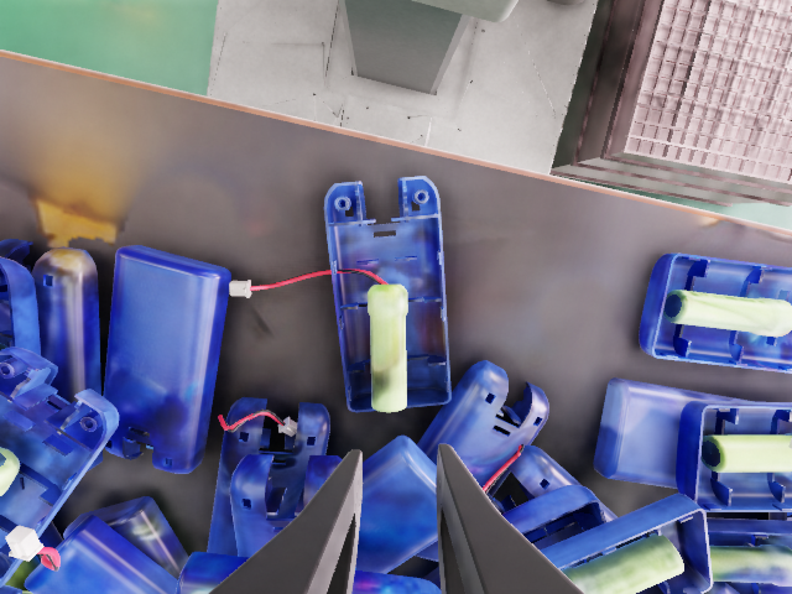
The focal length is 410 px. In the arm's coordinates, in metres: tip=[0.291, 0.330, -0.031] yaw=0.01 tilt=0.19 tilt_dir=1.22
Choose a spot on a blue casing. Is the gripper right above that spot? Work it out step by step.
Blue casing: at (634, 408)
Where the gripper would land: (394, 389)
Gap right in the image ≈ 0.100 m
Gap up in the image ≈ -0.013 m
Image right, in the arm's axes = (cos(yaw), sin(yaw)) = (cos(0.01), sin(0.01)) = (1.000, 0.010)
Image up, in the arm's axes = (-sin(yaw), cos(yaw)) = (-0.010, 1.000)
Move = gap right · image right + gap up · image up = 0.100 · (1.000, 0.010) + (-0.013) · (-0.010, 1.000) = (0.100, -0.012) m
Goal = tip + move = (0.291, 0.330) + (0.100, -0.012) = (0.391, 0.318) m
Length of the move = √(0.100² + (-0.012)²) = 0.101 m
Lined up (within 0.02 m)? 0.101 ≥ 0.02, so no
